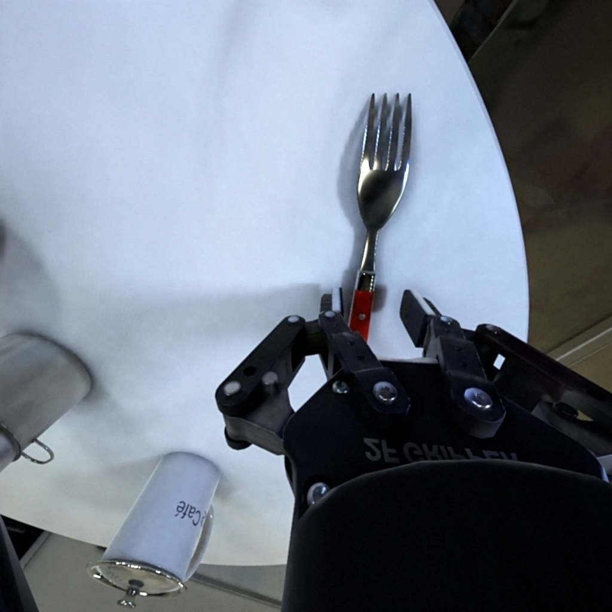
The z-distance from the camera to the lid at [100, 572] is 228 millimeters.
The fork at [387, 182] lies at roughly 131 millimeters from the camera.
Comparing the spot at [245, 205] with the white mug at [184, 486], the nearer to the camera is the spot at [245, 205].
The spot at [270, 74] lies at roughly 122 millimeters from the camera.
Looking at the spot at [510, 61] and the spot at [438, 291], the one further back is the spot at [510, 61].
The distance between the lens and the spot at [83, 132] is 141 millimeters.
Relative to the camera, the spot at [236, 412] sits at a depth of 76 millimeters.
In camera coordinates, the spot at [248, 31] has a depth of 115 millimeters.
